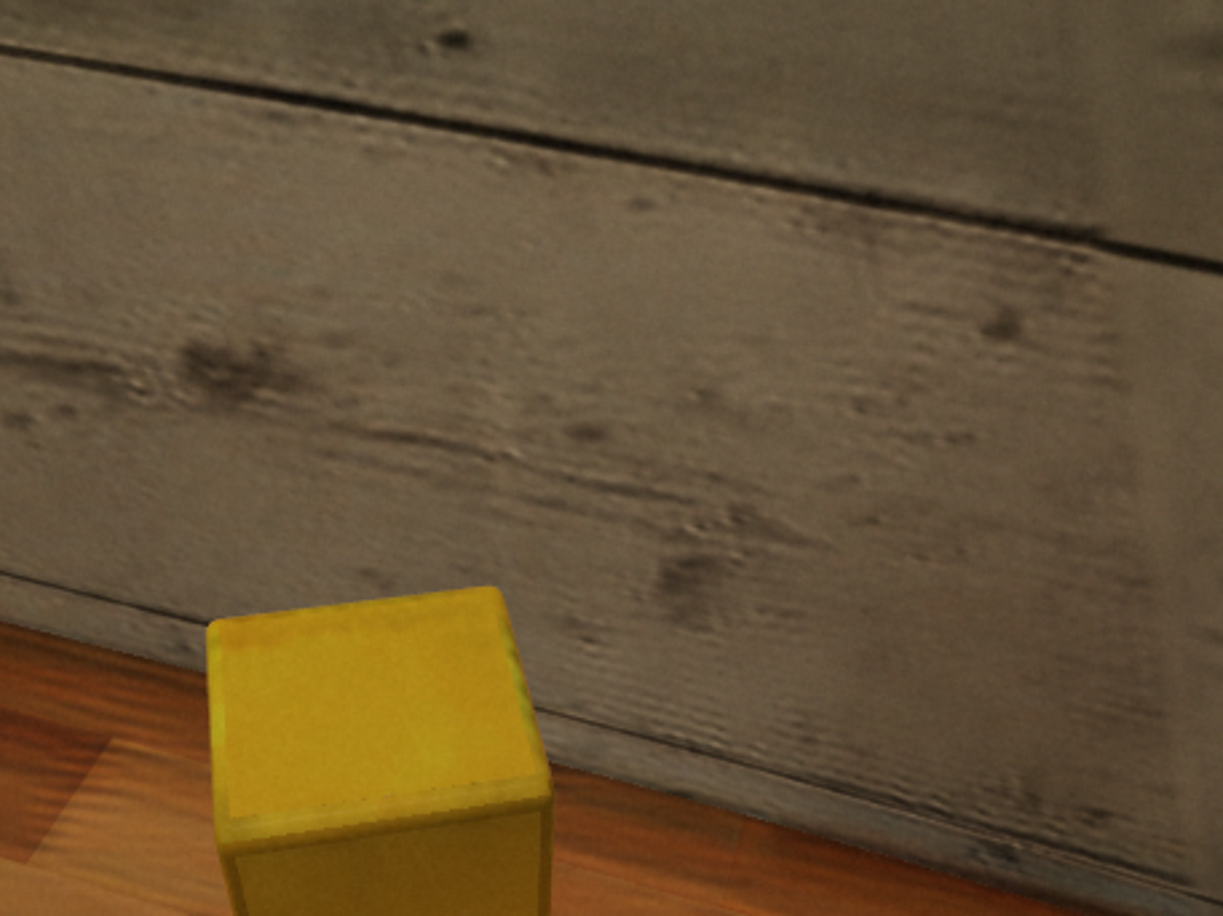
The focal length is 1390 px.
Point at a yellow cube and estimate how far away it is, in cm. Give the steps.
Location: (400, 898)
Edge pixels: (214, 820), (548, 764)
Apparent span = sqrt((548 - 214)^2 + (820 - 764)^2) = 339 px
Actual span: about 2.9 cm
Depth = focal length * actual span / apparent span = 1390 * 2.9 / 339 = 11.9 cm
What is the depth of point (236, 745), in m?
0.124
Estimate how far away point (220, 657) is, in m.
0.132
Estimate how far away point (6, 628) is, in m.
0.275
